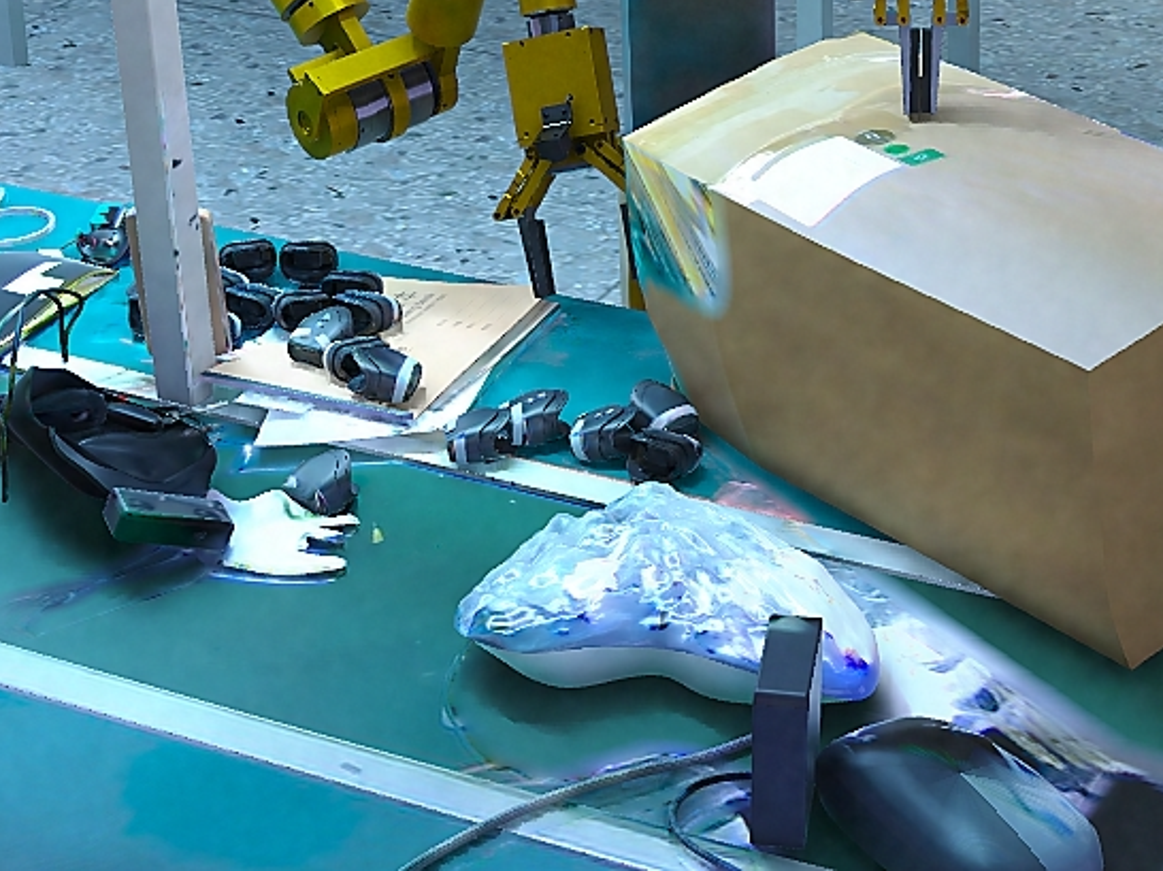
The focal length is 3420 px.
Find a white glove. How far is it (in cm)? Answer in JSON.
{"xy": [263, 533], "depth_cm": 276.4}
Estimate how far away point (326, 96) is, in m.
3.057
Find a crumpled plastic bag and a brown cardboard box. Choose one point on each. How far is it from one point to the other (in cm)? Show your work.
Crumpled plastic bag: pixel (588, 629), depth ≈ 251.5 cm
Brown cardboard box: pixel (985, 254), depth ≈ 256.3 cm
Difference across the image ≈ 40.4 cm
Depth difference = 256.3 - 251.5 = 4.8 cm
Total distance = √(difference across the image² + depth difference²) = √(40.4² + 4.8²) = 40.7 cm
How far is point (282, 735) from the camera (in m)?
2.493
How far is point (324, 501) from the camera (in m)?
2.796
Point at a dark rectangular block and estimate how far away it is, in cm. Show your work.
Pixel: (784, 716)
Edges: (781, 847), (789, 615)
Size in the image = √((789 - 781)² + (847 - 615)²) = 232 px
Actual size ≈ 16.1 cm
Depth = focal length × actual size / size in the image = 3420 × 16.1 / 232 = 237.3 cm
